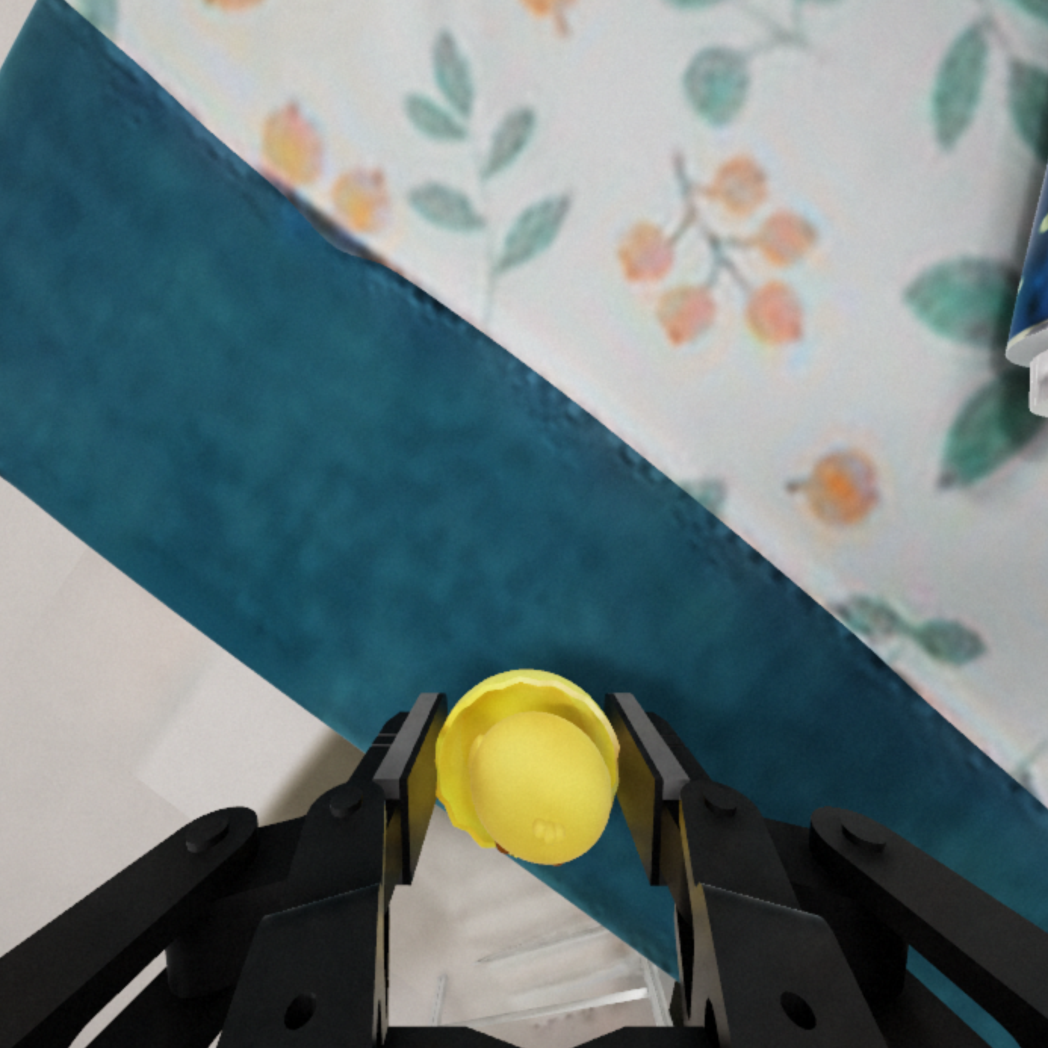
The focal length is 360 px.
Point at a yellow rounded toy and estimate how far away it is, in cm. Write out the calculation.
Pixel: (546, 787)
Edge pixels: (479, 818), (601, 757)
Size in the image = sqrt((601 - 479)^2 + (818 - 757)^2) = 136 px
Actual size: about 3.0 cm
Distance from the camera = focal length * actual size / size in the image = 360 * 3.0 / 136 = 7.9 cm
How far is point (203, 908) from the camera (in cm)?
4.9
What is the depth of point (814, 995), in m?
0.033
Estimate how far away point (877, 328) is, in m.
0.125
